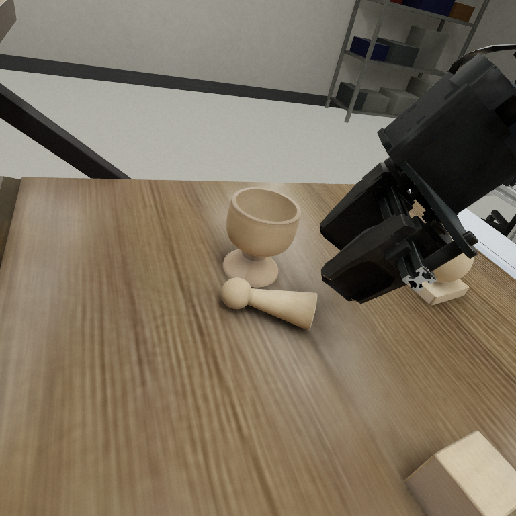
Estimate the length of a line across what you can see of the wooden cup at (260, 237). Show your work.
Actual span ≈ 4.4 cm
Endpoints: (226, 229), (290, 245)
Span in pixels = √((290 - 226)² + (245 - 229)²) = 66 px
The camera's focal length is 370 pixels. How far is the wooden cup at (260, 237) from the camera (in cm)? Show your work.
Depth = focal length · actual span / span in pixels = 370 · 4.4 / 66 = 24.7 cm
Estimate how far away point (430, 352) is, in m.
0.25
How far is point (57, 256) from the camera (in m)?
0.25
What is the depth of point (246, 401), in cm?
19.4
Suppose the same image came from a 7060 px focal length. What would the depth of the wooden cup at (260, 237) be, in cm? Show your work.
Depth = focal length · actual span / span in pixels = 7060 · 4.4 / 66 = 470.7 cm
